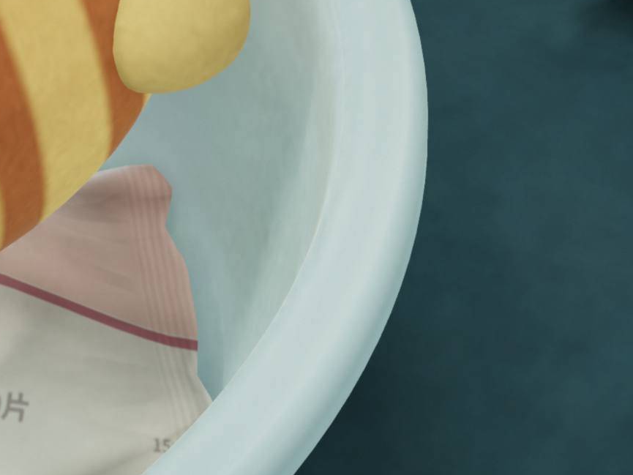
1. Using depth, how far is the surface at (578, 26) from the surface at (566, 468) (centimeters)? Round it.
13
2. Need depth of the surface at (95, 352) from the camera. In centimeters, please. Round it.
36
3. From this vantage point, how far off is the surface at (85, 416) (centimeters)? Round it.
35
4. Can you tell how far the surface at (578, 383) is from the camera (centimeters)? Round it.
40
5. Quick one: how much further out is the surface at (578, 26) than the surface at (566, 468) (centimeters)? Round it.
8
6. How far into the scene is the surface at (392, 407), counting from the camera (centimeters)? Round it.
39
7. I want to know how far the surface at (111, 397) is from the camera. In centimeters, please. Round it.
36
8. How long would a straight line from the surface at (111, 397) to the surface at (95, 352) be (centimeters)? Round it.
1
